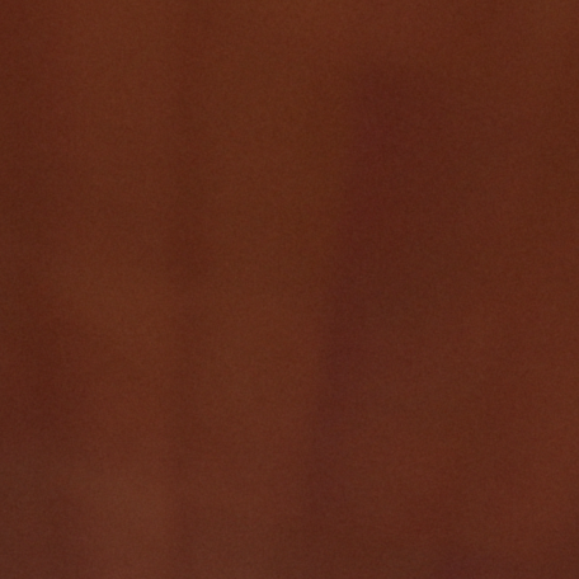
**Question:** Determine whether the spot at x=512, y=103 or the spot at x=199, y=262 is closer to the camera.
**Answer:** the spot at x=512, y=103

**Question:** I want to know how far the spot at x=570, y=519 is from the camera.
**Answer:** about 0.544 meters

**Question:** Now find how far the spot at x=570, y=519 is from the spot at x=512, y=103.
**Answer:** about 0.164 meters

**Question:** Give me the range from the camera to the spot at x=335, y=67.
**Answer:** about 0.433 meters

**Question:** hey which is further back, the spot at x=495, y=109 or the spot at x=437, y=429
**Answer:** the spot at x=437, y=429

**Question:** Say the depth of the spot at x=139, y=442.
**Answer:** about 0.569 meters

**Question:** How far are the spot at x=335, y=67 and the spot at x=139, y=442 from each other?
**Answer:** about 0.178 meters

